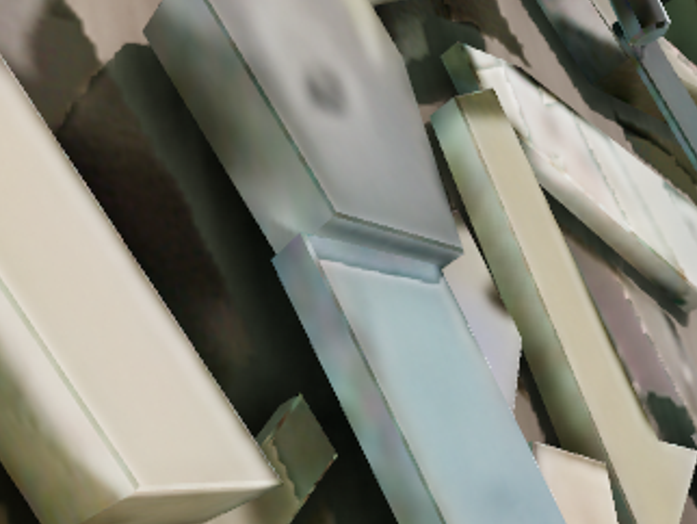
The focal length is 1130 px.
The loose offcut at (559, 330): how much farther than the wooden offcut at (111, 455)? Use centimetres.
about 9.3cm
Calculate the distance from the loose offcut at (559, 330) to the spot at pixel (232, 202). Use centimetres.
about 7.5cm
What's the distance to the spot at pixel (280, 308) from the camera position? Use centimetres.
about 20.3cm
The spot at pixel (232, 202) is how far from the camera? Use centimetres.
about 20.7cm
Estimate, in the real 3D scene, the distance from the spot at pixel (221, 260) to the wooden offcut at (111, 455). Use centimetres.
about 6.4cm
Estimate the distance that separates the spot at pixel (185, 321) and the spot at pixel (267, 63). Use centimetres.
about 4.4cm
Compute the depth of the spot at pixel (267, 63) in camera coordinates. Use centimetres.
about 18.2cm
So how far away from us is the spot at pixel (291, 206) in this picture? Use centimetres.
about 18.4cm
